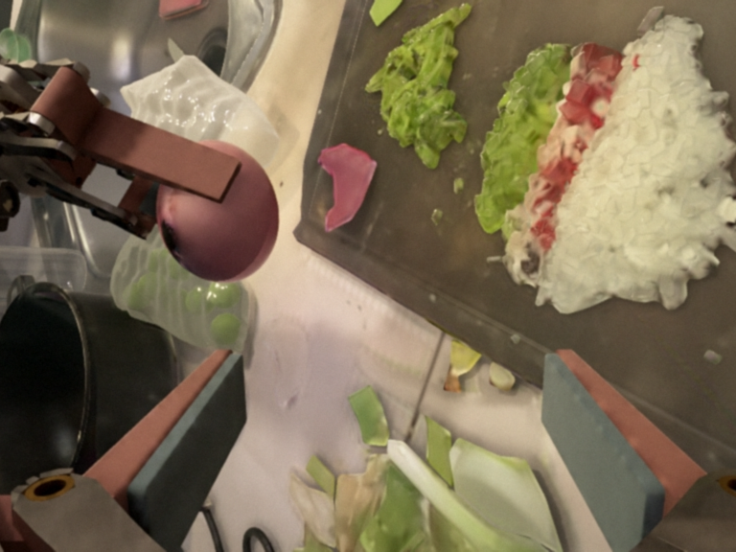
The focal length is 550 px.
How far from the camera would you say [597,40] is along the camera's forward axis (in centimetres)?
24.3

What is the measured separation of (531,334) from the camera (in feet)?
0.87

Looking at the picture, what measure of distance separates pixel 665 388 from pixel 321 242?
22.6 centimetres

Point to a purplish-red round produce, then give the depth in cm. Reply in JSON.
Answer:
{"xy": [245, 232], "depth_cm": 23.9}

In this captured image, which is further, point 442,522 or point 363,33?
point 363,33

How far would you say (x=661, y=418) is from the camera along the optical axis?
0.722ft

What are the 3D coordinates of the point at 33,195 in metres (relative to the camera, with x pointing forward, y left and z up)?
(0.301, 0.177, 0.042)

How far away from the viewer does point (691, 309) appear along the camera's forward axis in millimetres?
213

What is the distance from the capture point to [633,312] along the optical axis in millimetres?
229

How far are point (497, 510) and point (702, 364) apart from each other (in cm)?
12.6

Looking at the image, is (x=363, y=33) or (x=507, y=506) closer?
(x=507, y=506)

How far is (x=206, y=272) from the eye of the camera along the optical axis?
0.24 metres

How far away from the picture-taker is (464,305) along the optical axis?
29.2 cm

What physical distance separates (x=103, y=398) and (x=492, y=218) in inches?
14.38

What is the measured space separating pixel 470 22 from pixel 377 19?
0.226 ft

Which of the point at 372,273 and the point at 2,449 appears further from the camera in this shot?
the point at 2,449

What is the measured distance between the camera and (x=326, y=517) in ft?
1.23

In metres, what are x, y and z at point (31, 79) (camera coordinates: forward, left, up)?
(0.245, 0.145, 0.085)
